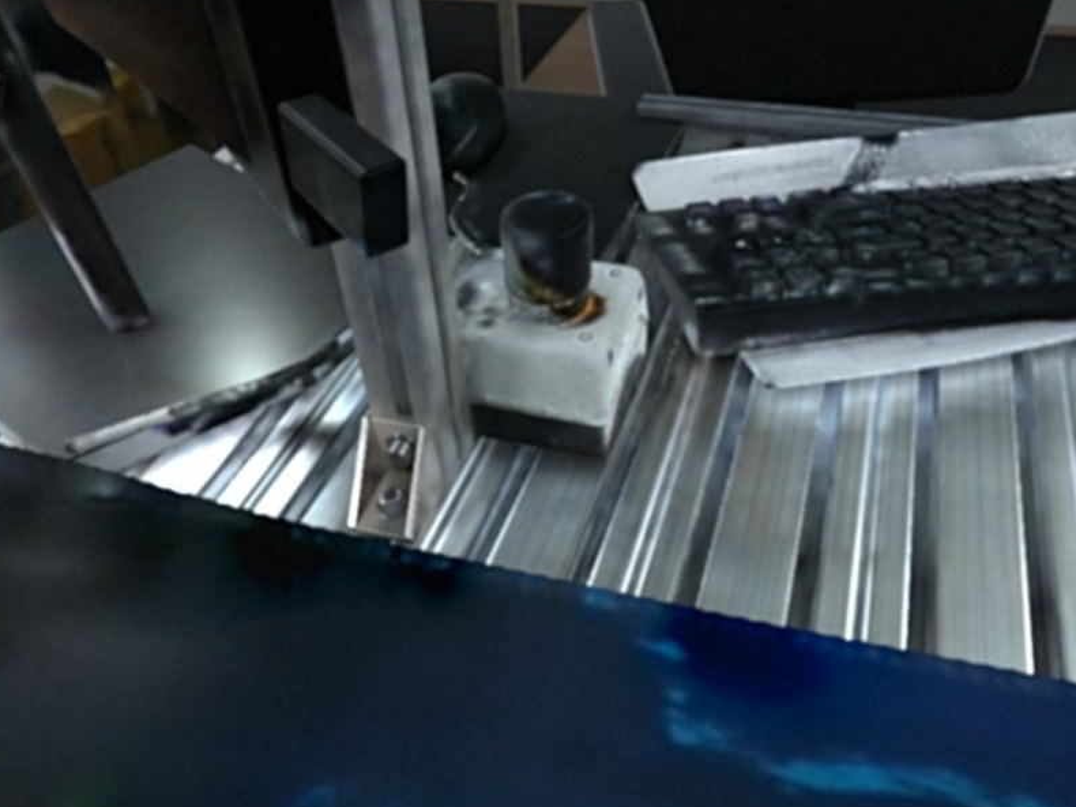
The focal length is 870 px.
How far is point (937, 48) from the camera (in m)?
1.049
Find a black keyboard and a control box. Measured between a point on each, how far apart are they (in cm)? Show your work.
Black keyboard: at (895, 228), depth ≈ 42.9 cm
Control box: at (549, 359), depth ≈ 33.7 cm
Difference in the image plane ≈ 18.9 cm
Depth difference = 42.9 − 33.7 = 9.2 cm
Straight-line distance = √(difference in the image plane² + depth difference²) = √(18.9² + 9.2²) = 21.0 cm
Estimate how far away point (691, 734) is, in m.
0.274
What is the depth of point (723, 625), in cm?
29.6
